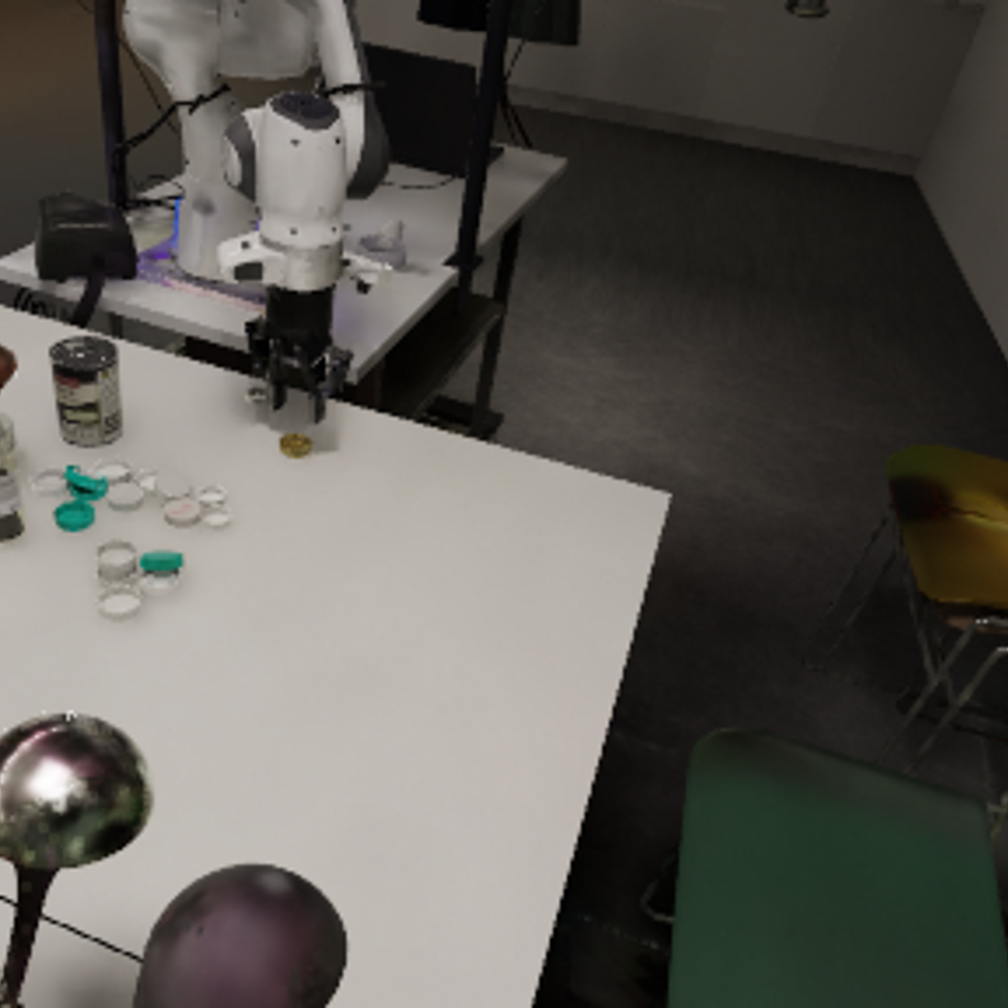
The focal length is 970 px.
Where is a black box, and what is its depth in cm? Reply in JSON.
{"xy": [110, 246], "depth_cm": 142.0}
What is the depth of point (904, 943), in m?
1.05
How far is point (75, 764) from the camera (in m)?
0.45
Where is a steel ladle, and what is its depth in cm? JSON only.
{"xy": [103, 778], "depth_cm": 45.0}
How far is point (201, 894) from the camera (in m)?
0.41
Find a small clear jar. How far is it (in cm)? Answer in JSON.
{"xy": [1, 523], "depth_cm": 95.8}
